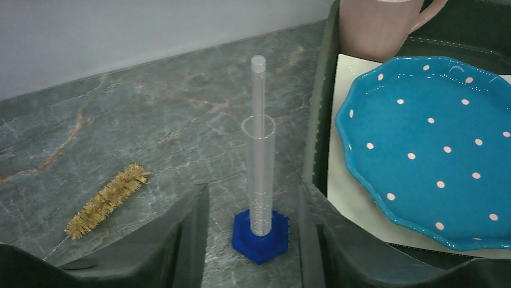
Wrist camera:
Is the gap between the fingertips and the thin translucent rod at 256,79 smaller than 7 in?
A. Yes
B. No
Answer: A
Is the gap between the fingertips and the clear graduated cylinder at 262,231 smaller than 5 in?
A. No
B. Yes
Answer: A
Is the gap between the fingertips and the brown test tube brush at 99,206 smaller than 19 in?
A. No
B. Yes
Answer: B
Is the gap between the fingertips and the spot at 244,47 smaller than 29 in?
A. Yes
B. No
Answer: A
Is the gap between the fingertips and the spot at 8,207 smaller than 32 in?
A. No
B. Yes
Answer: B
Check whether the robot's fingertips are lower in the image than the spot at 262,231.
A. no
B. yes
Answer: A
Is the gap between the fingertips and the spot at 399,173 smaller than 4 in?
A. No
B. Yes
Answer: A
